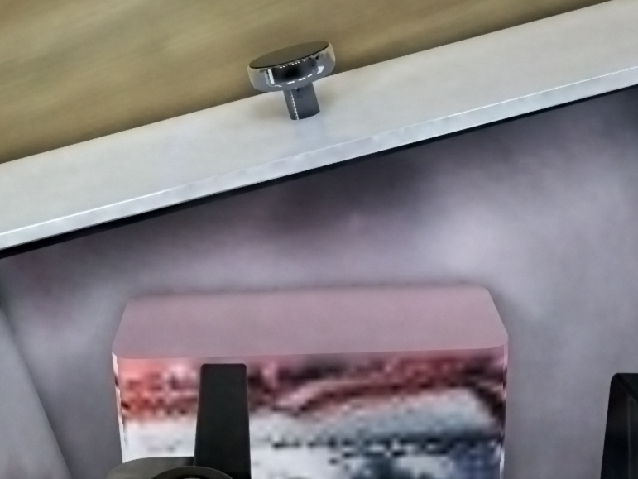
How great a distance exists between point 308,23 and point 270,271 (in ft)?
0.174

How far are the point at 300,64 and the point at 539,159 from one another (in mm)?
64

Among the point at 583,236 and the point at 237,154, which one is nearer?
the point at 237,154

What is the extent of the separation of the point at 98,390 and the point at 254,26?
87 mm

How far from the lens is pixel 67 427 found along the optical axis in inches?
9.25

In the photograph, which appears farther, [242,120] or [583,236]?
[583,236]

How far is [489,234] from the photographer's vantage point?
221mm

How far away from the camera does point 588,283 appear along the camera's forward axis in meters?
0.226

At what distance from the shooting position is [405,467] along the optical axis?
0.206 m

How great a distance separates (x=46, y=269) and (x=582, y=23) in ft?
0.394

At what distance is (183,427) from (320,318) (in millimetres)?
34

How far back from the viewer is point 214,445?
0.137 m

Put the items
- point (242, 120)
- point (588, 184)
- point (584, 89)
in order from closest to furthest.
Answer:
point (584, 89) < point (242, 120) < point (588, 184)

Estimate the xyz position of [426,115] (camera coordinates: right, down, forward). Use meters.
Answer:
(0.017, -0.020, 0.165)

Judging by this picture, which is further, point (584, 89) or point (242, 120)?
point (242, 120)

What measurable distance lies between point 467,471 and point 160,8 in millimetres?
110

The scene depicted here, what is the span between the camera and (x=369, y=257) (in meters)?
0.222

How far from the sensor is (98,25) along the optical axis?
210 millimetres

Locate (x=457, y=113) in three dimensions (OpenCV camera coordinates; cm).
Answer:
(2.1, -2.0, 16.2)

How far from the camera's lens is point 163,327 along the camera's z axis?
0.683 feet

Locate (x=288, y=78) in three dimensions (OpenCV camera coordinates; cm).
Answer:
(-0.5, -2.7, 17.6)

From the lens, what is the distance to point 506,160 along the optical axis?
0.215 m

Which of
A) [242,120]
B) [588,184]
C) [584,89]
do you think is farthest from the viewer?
[588,184]
